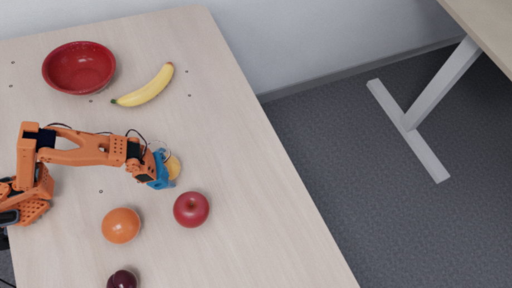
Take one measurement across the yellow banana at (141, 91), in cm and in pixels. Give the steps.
Physical size ~ 15.6 cm
Edges: (122, 105), (173, 71)
Size in the image = sqrt((173 - 122)**2 + (105 - 71)**2) = 61 px
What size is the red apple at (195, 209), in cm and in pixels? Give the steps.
Physical size ~ 7.5 cm
Edges: (172, 209), (210, 209)
Size in the image = 210 - 172 = 38 px
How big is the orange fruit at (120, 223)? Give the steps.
Physical size ~ 7.1 cm
Edges: (120, 207), (120, 244)
Size in the image = 244 - 207 = 37 px
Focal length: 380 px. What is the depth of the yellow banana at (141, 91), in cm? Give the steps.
Depth = focal length * physical size / size in the image = 380 * 15.6 / 61 = 97.2 cm
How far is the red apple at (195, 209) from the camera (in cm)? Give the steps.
Depth = focal length * physical size / size in the image = 380 * 7.5 / 38 = 75.0 cm
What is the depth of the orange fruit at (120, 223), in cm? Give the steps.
Depth = focal length * physical size / size in the image = 380 * 7.1 / 37 = 72.9 cm
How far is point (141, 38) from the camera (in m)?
1.071
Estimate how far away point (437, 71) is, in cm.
228.5
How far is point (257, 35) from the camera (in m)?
1.507
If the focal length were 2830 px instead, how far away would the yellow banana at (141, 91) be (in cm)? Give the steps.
Depth = focal length * physical size / size in the image = 2830 * 15.6 / 61 = 723.7 cm
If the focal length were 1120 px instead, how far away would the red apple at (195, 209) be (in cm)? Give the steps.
Depth = focal length * physical size / size in the image = 1120 * 7.5 / 38 = 221.1 cm
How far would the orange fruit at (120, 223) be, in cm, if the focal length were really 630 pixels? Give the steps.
Depth = focal length * physical size / size in the image = 630 * 7.1 / 37 = 120.9 cm
